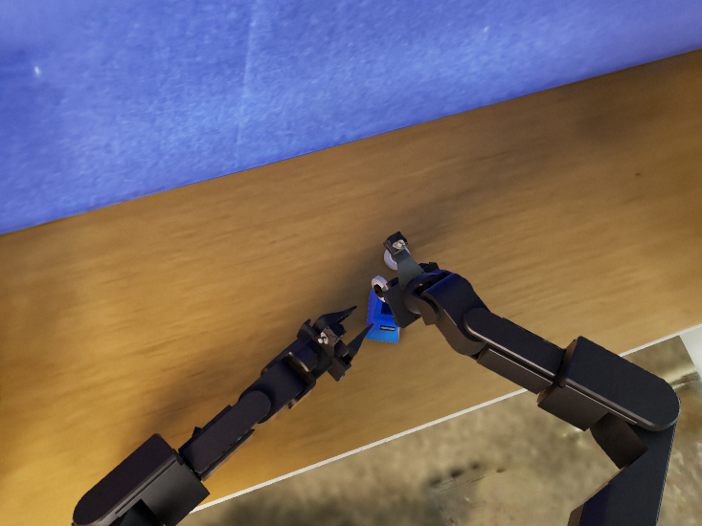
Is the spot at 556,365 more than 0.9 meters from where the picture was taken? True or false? true
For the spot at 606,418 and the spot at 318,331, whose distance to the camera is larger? the spot at 318,331
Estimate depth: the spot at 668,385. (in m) 1.23 meters
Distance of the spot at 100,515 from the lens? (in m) 1.23 meters
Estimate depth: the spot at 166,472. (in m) 1.26 meters
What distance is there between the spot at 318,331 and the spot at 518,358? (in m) 0.35 meters
